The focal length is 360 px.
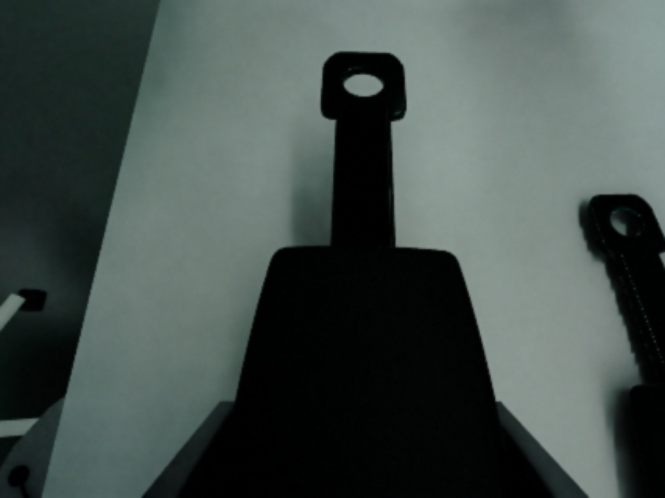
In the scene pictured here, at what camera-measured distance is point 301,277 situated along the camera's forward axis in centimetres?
7.6

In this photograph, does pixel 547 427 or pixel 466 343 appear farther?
pixel 547 427

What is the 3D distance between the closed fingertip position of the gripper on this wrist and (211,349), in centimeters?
9.0

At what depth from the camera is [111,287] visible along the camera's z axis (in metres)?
0.164

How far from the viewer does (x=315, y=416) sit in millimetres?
61

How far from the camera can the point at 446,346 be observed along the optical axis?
0.218 feet

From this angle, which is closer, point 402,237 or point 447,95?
point 402,237

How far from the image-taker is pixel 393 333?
6.8 centimetres

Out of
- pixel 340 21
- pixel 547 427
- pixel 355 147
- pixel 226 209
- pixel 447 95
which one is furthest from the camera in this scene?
pixel 340 21

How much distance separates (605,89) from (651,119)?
0.029 m

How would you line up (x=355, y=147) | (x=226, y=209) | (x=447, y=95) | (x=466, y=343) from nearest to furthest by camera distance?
(x=466, y=343)
(x=355, y=147)
(x=226, y=209)
(x=447, y=95)

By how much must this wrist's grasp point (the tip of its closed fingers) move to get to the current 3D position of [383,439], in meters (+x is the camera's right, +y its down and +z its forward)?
(0.002, -0.015, -0.023)

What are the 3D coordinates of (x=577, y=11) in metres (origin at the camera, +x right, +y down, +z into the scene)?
(0.156, -0.151, 0.219)

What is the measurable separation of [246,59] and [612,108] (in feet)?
0.688

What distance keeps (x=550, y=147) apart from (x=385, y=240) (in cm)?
14.1

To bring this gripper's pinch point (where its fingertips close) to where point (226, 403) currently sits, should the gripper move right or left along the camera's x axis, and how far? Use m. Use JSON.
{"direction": "left", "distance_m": 0.030}

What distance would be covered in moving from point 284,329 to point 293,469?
0.077ft

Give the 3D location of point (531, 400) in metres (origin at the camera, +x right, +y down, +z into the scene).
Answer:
(0.079, 0.060, 0.137)

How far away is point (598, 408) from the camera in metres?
0.134

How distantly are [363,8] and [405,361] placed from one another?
23.9 cm

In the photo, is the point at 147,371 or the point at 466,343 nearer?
the point at 466,343

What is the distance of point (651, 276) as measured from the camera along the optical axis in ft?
0.475

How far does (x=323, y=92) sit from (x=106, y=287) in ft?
0.417

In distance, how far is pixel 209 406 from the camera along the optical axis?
0.143m

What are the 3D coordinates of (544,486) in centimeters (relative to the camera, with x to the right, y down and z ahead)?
(3.3, 3.7, 5.4)

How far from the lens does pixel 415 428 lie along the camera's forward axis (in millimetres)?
59

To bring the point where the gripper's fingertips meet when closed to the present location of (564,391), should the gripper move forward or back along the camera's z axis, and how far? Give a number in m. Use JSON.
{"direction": "forward", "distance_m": 0.057}
